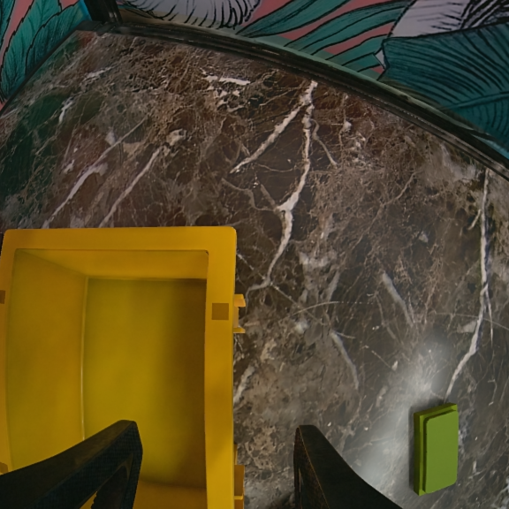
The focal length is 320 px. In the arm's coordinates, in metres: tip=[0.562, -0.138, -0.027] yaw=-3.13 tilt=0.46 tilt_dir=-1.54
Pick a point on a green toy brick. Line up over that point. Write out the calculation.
Green toy brick: pixel (430, 475)
Going straight down, the gripper lands at: (220, 419)
Offset right in the picture: about 0.131 m
Offset up in the picture: about -0.071 m
Picture right, in the arm's axes = (cos(yaw), sin(yaw)) = (cos(-3.13), sin(-3.13)) = (-1.000, -0.012)
Picture up, in the arm's axes = (-sin(yaw), cos(yaw)) = (0.012, -1.000)
Move = offset right * picture right + offset up * picture up = 0.131 * (-1.000, -0.012) + (-0.071) * (0.012, -1.000) = (-0.132, 0.069) m
Goal = tip + move = (0.562, -0.138) + (-0.132, 0.069) = (0.430, -0.069) m
Distance to move = sqrt((-0.132)^2 + 0.069^2) = 0.149 m
Already lined up (within 0.02 m)? 0.149 >= 0.02, so no
